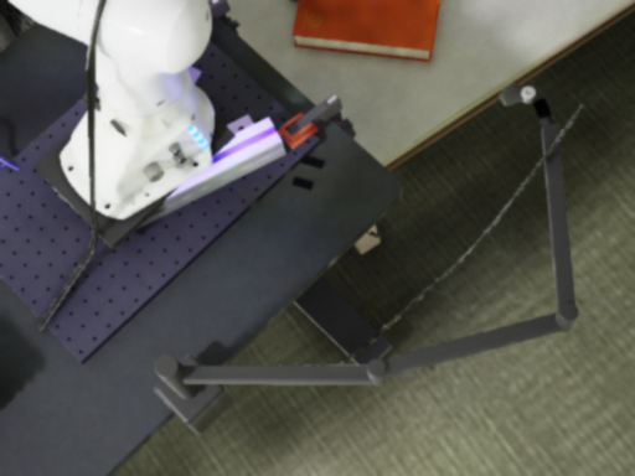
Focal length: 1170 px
> Say whether the spot at <207, 296> sits closer to the lens than the spot at <569, 186> does.
yep
> For this image, determine the depth of the spot at <354, 60>. Answer in a sentence.
The depth is 2.05 metres.
> Is the spot at <607, 336> out past 3.9 metres from the camera?
nope
> What's the distance between the spot at <569, 186> and the spot at <354, 60>? Answer in a sentence.
I'd say 0.61 metres.
> I'd like the distance from the camera to the spot at <535, 455>. Tell me briefly.
2.24 metres, roughly.
> Give the 3D distance separating the spot at <607, 336> and the spot at <535, 455>. Tell me briefly.
Roughly 0.28 metres.
> For the log: distance between the spot at <207, 296> and the spot at <598, 295>? Tell me briefly.
~1.00 metres
